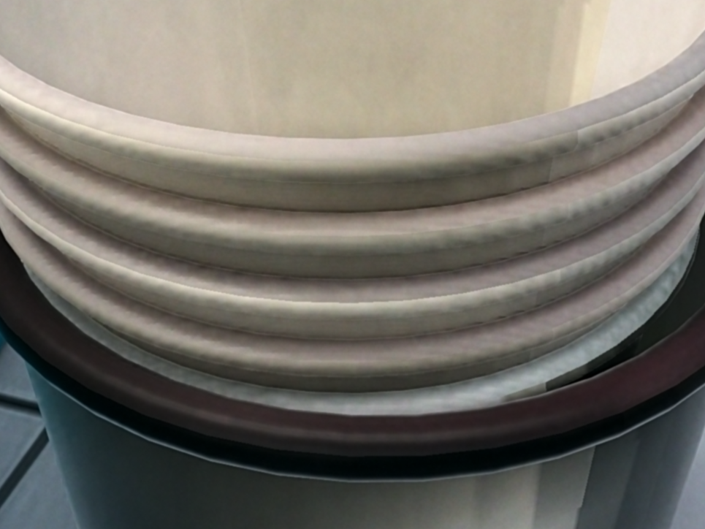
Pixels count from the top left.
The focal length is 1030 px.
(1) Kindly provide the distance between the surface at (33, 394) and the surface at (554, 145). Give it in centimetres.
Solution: 17.0
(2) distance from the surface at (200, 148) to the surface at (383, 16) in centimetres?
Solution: 7.2
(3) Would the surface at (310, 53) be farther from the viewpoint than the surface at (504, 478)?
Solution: Yes.
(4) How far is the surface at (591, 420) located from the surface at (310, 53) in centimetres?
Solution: 7.2
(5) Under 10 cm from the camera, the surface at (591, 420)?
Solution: Yes.
